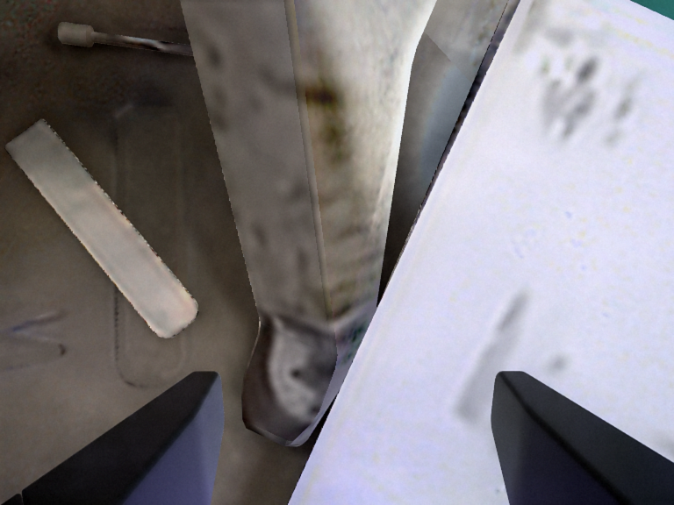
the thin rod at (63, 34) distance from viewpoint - 213 mm
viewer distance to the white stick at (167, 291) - 201 mm
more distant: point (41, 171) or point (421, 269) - Point (41, 171)
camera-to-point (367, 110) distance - 138 mm
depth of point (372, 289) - 176 mm
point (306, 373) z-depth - 171 mm
